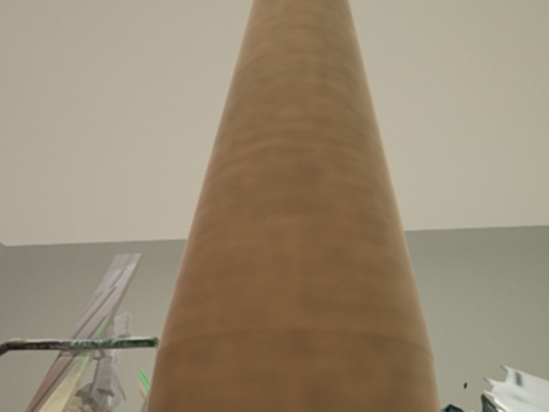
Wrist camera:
Question: I need to know which of pixel 283,98 and pixel 250,279 is farther from the camera.
Answer: Pixel 283,98.

Question: I need to know which of pixel 237,207 and pixel 353,33 is farther from the camera.
Answer: Pixel 353,33.

Question: I need to know which of pixel 350,188 and pixel 180,394 is farther from the camera.
Answer: Pixel 350,188.

Question: How far does pixel 401,279 lie from the point of view of this shot in cm? Spell it out.
Answer: Ten centimetres.

